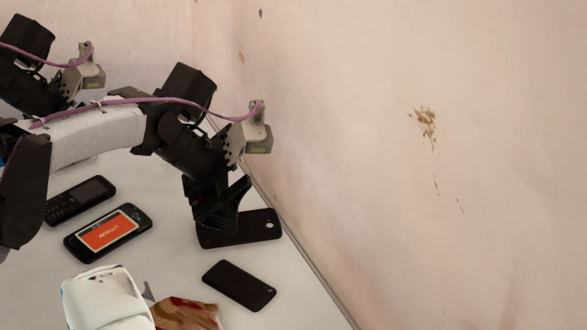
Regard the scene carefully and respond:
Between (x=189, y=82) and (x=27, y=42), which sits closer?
(x=189, y=82)

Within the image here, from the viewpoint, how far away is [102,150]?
111.1 centimetres

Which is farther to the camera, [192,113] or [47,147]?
[192,113]

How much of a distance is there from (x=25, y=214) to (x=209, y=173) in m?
0.342

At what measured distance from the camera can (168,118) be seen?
46.54 inches

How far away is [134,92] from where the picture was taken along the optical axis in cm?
118.7

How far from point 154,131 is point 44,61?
11.20 inches

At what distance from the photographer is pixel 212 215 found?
1289 millimetres

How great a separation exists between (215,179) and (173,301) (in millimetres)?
181

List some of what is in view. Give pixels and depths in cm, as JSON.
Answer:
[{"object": "black back cover", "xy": [228, 273], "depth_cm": 134.0}, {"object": "orange phone battery", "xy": [94, 237], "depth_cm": 138.4}, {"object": "black open back phone", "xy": [134, 211], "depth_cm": 143.1}, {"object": "black keypad phone", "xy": [97, 186], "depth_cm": 146.8}]

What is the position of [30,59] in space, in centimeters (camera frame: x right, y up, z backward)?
(-40.5, 16.2, -138.7)

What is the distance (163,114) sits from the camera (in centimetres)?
117.1

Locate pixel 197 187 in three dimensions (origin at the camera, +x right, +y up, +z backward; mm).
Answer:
(-138, -32, -1294)

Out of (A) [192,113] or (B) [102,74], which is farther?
(B) [102,74]

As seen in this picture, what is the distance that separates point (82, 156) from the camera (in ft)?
3.550

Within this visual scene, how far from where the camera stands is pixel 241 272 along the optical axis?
1.343 meters

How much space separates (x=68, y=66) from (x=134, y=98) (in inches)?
10.99

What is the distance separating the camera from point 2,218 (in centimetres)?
97.5
